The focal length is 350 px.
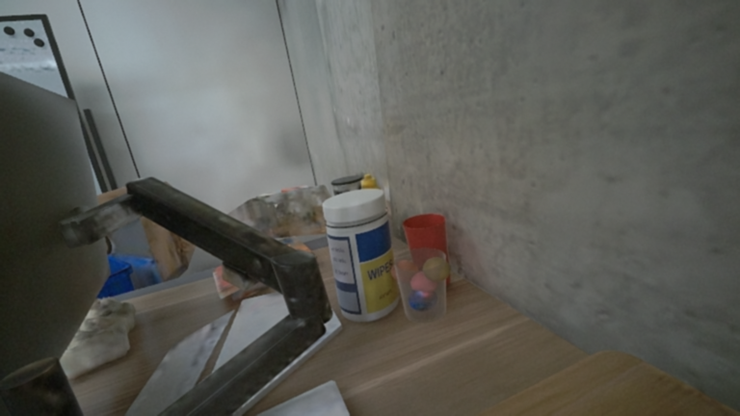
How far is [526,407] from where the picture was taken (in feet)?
1.11

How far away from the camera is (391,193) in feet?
3.02

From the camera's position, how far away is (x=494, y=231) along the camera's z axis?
0.56 m

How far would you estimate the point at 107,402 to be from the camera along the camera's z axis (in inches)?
19.90

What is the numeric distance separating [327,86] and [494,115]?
0.91 metres

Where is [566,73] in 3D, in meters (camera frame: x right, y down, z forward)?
(0.216, -0.148, 0.382)

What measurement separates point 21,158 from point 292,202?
69.6 cm

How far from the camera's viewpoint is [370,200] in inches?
22.04

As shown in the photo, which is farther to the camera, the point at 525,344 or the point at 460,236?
the point at 460,236

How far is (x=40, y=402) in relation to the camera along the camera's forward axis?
0.25m

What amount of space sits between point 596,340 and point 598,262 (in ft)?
0.34

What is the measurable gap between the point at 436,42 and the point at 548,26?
23.2 centimetres

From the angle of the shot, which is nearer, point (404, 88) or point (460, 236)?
point (460, 236)

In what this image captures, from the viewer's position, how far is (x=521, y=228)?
501 mm

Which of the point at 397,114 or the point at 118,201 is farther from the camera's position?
the point at 397,114

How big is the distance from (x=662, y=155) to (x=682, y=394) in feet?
0.73

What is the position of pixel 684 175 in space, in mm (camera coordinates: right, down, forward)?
(273, -28, 301)

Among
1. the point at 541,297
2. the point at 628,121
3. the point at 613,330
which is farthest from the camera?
the point at 541,297

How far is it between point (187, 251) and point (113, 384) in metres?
0.98

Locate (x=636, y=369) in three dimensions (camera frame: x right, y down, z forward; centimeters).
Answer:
(27.7, 16.8, 36.1)

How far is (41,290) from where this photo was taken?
36.8 cm

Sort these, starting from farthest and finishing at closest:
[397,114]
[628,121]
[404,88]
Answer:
[397,114] → [404,88] → [628,121]

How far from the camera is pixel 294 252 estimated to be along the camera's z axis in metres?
0.41
